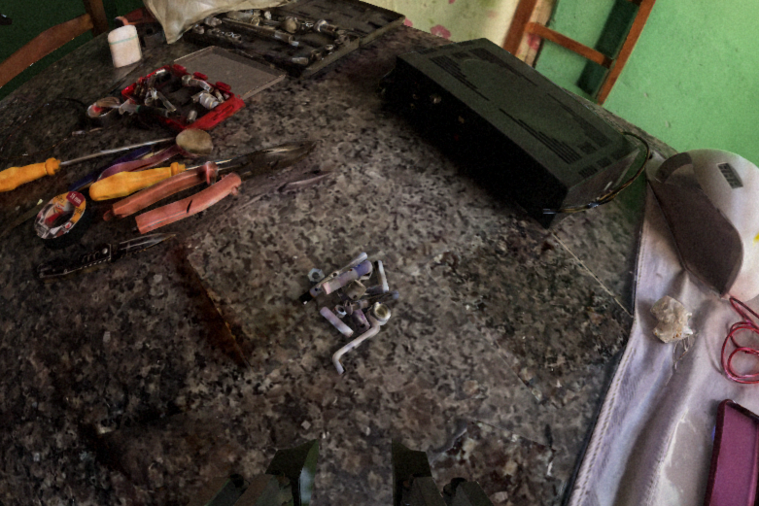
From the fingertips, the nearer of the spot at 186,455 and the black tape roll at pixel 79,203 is the spot at 186,455.
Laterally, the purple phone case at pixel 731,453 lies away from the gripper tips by 34.9 cm to the right.
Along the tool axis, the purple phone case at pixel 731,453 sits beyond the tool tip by 10.5 cm.
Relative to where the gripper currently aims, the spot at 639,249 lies 30.5 cm to the right and 11.0 cm up.
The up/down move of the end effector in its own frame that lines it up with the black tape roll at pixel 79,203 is 15.5 cm up.
